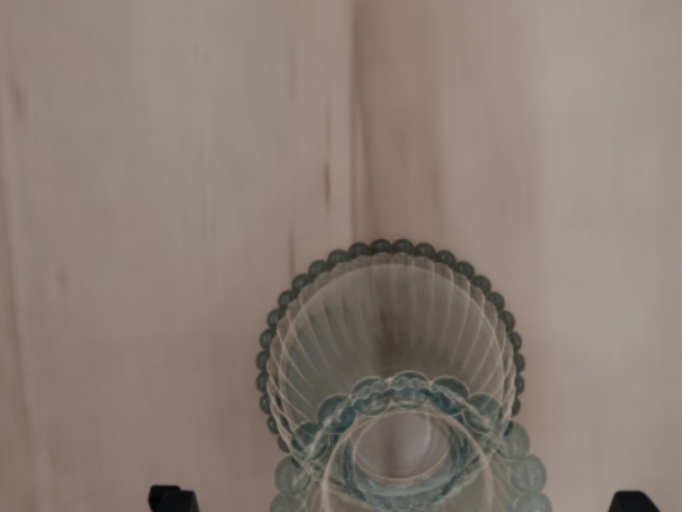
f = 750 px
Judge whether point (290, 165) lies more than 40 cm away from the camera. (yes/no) No.
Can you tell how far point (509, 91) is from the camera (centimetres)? Approx. 19 cm.
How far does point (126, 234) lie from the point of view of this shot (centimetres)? Approx. 20 cm.
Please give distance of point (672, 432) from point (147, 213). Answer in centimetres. Approx. 15 cm.
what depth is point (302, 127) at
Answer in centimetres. Approx. 19 cm.
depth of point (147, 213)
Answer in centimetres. Approx. 20 cm.
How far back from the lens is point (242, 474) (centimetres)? Approx. 20 cm.
